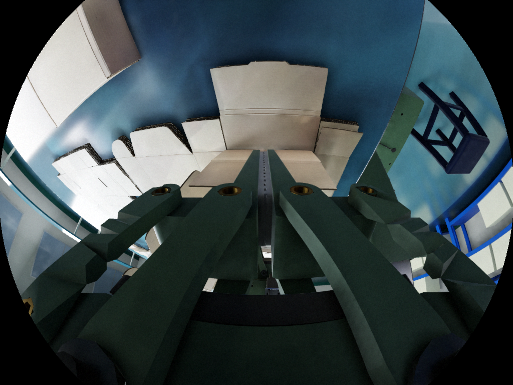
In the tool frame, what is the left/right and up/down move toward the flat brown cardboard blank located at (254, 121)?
Left: 1.0 cm, up: 2.8 cm.
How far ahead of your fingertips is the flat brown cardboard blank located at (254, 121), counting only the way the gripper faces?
Approximately 8.8 cm.
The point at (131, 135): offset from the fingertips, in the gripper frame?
Left: 19.2 cm, up: 2.4 cm, forward: 10.2 cm.
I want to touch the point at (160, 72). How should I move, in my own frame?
Left: 11.5 cm, up: 9.5 cm, forward: 7.2 cm.
